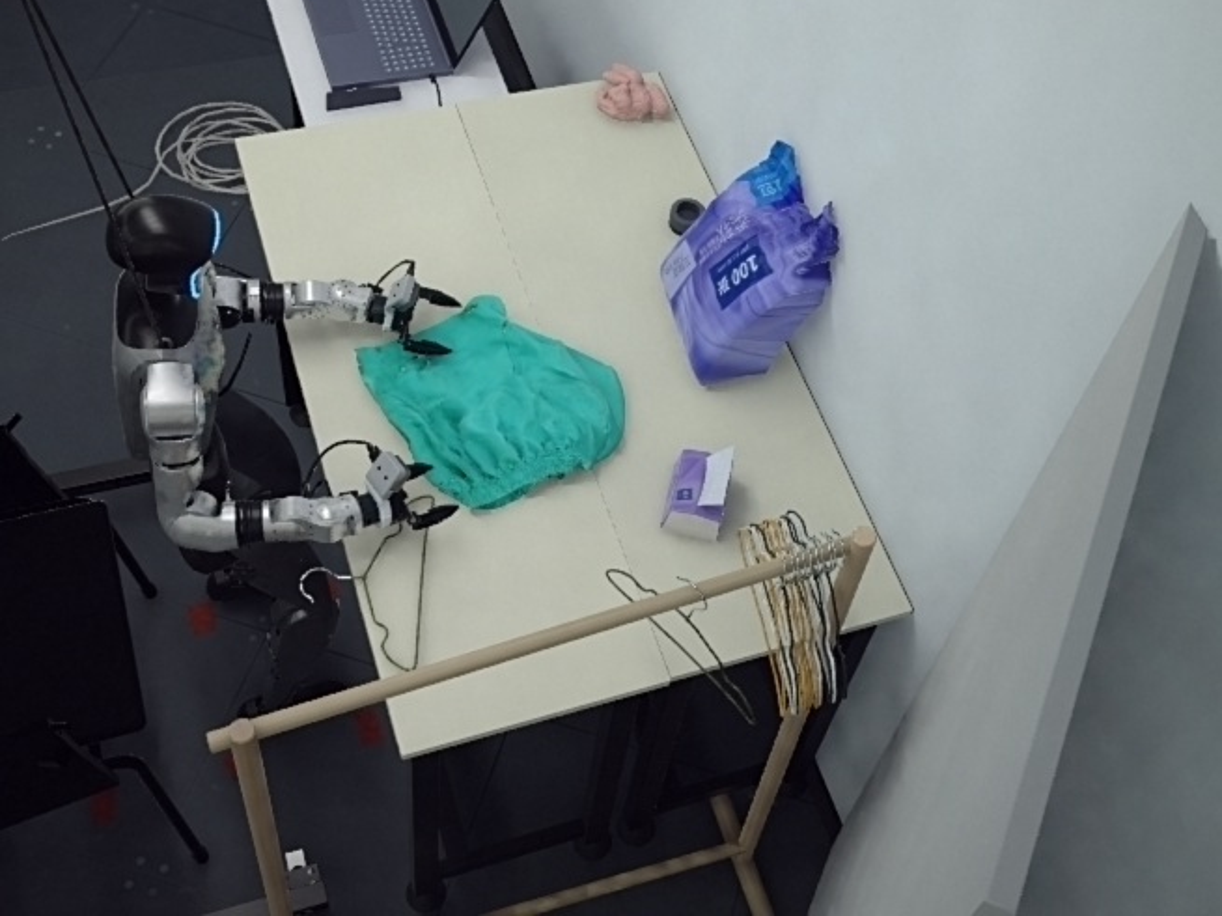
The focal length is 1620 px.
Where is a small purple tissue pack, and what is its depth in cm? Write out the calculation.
Position in the image: (691, 510)
Endpoints: (688, 535), (706, 451)
Size in pixels = √((706 - 688)² + (535 - 451)²) = 86 px
Actual size ≈ 13.3 cm
Depth = focal length · actual size / size in pixels = 1620 · 13.3 / 86 = 250.5 cm
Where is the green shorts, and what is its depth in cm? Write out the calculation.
Position in the image: (525, 388)
Endpoints: (405, 439), (591, 358)
Size in pixels = √((591 - 405)² + (439 - 358)²) = 203 px
Actual size ≈ 34.2 cm
Depth = focal length · actual size / size in pixels = 1620 · 34.2 / 203 = 272.9 cm
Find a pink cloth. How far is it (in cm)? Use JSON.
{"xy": [611, 103], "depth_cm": 298.7}
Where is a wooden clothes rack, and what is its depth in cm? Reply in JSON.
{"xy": [243, 739], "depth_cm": 186.4}
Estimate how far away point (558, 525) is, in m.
2.479
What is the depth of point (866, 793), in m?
2.720
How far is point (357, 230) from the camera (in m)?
2.764
